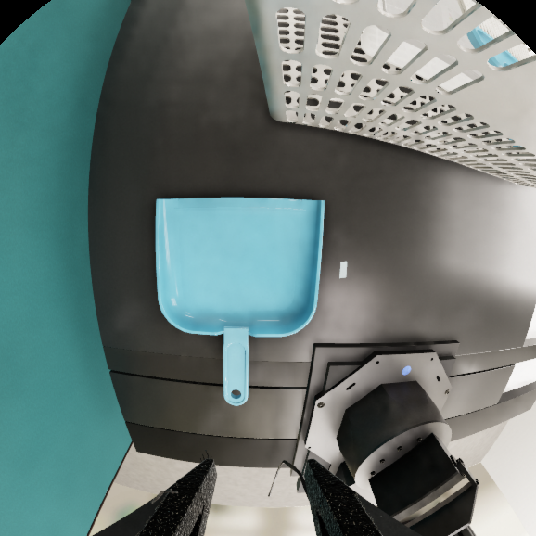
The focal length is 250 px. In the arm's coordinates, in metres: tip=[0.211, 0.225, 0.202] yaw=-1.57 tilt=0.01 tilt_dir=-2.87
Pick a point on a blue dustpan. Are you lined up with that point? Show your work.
Blue dustpan: pixel (270, 246)
Where the gripper would land: (261, 334)
Offset right in the image ~ 0.008 m
Offset up in the image ~ 0.078 m
Image right, in the arm's axes = (cos(yaw), sin(yaw)) = (cos(-1.57), sin(-1.57)) = (0.001, -1.000)
Image up, in the arm's axes = (-sin(yaw), cos(yaw)) = (1.000, 0.001)
Move = offset right * image right + offset up * image up = 0.008 * (0.001, -1.000) + 0.078 * (1.000, 0.001) = (0.078, -0.008) m
Goal = tip + move = (0.211, 0.225) + (0.078, -0.008) = (0.289, 0.217) m
Distance to move = sqrt(0.078**2 + (-0.008)**2) = 0.078 m
Lined up (within 0.02 m)? 0.078 >= 0.02, so no
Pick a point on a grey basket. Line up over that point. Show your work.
Grey basket: pixel (265, 24)
Where the gripper would land: (261, 334)
Offset right in the image ~ 0.003 m
Offset up in the image ~ 0.180 m
Image right, in the arm's axes = (cos(yaw), sin(yaw)) = (cos(-1.57), sin(-1.57)) = (0.001, -1.000)
Image up, in the arm's axes = (-sin(yaw), cos(yaw)) = (1.000, 0.001)
Move = offset right * image right + offset up * image up = 0.003 * (0.001, -1.000) + 0.180 * (1.000, 0.001) = (0.180, -0.003) m
Goal = tip + move = (0.211, 0.225) + (0.180, -0.003) = (0.391, 0.222) m
Distance to move = sqrt(0.180**2 + (-0.003)**2) = 0.180 m
Lined up before the move (within 0.02 m)? 0.180 >= 0.02, so no
